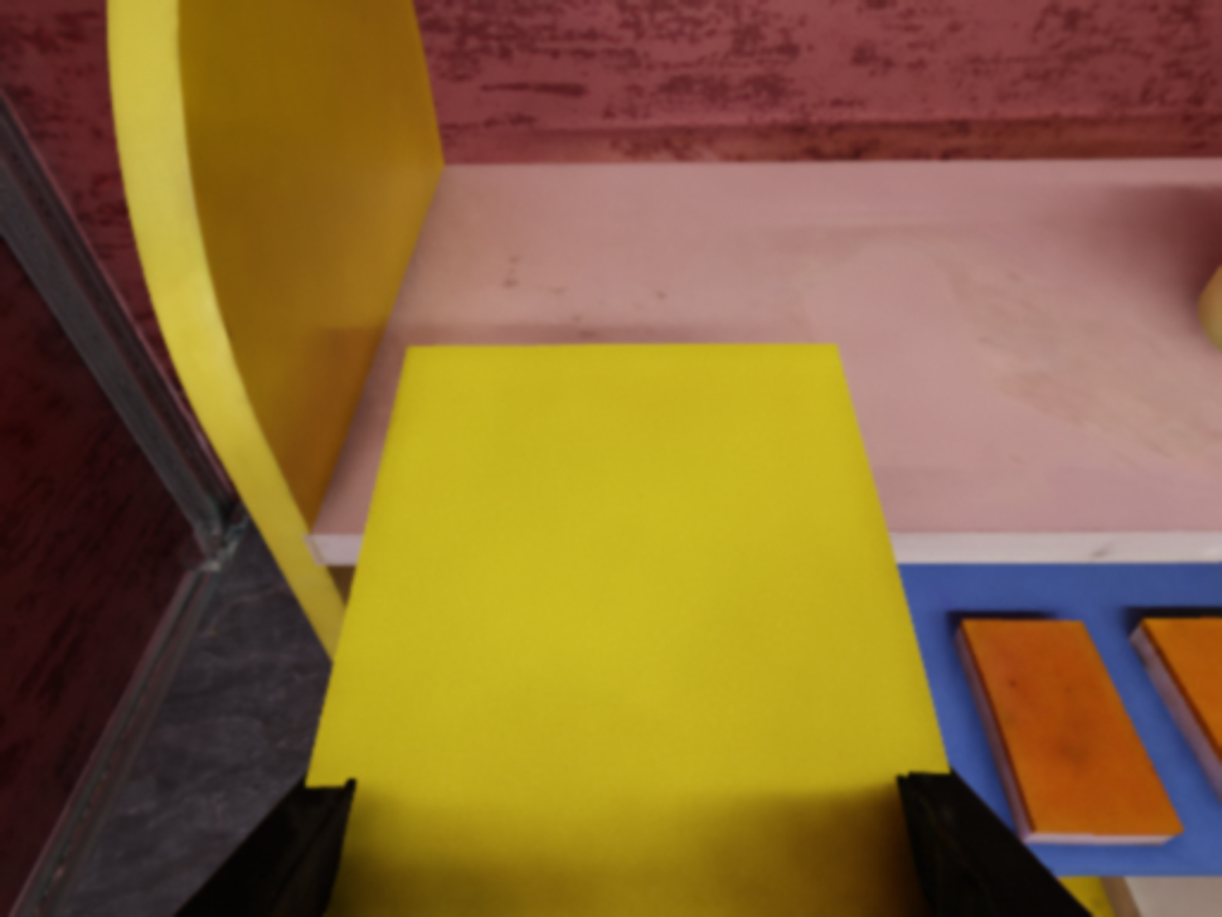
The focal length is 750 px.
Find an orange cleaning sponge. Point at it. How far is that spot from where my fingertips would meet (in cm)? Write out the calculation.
Where the fingertips would meet: pixel (626, 749), depth ≈ 9.9 cm
Orange cleaning sponge: pixel (1106, 786), depth ≈ 36.8 cm
Ahead = object depth - fingertip depth = 36.8 - 9.9 = 26.9 cm
Right of the fingertips ≈ 24.2 cm
Down from the fingertips ≈ 12.3 cm
Straight-line distance = sqrt(ahead^2 + right^2 + down^2) = sqrt(26.9^2 + 24.2^2 + 12.3^2) = 38.2 cm
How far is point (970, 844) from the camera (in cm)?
7.1
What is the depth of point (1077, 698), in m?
0.400
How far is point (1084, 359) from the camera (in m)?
0.221
